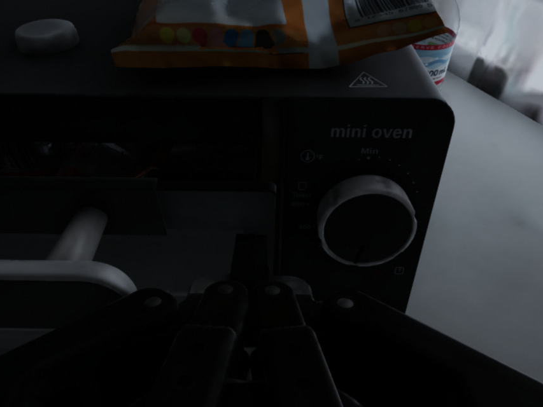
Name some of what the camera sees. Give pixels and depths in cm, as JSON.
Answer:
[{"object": "white disc", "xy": [46, 29], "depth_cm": 20.8}]

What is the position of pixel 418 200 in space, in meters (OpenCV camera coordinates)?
(0.066, -0.001, 0.203)

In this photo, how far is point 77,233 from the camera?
13.5 cm

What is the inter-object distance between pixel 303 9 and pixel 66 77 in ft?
0.346

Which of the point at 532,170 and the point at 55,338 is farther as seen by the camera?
the point at 532,170

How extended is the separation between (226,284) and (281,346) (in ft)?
0.112

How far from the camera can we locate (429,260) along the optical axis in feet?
1.272

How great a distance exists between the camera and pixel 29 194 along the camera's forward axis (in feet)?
0.466

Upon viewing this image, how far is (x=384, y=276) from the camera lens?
22.8cm

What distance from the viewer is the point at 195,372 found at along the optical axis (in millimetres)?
81

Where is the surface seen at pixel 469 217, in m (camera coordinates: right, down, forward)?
(0.189, 0.014, 0.430)

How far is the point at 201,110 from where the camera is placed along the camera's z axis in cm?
18.9

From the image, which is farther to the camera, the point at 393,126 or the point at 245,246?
the point at 393,126

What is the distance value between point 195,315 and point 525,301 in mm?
338

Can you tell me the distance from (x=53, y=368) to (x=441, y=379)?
79 mm

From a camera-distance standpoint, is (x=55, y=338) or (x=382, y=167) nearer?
(x=55, y=338)

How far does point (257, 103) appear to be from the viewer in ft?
0.614

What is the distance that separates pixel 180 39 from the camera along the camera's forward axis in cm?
17.6
